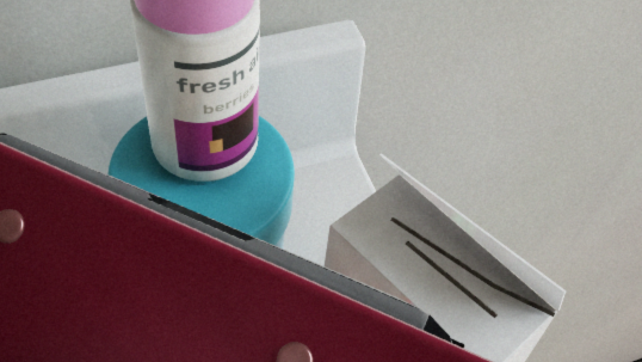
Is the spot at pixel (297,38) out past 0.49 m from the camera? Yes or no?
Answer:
no
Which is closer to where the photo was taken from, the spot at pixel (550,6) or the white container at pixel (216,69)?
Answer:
the white container at pixel (216,69)
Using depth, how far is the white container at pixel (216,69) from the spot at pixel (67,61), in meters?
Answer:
0.116 m
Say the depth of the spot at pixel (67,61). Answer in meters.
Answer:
0.338 m
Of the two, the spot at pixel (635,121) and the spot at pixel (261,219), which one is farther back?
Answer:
the spot at pixel (635,121)
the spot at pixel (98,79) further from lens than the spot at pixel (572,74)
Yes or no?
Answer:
no
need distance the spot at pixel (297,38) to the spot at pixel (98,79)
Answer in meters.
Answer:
0.087 m
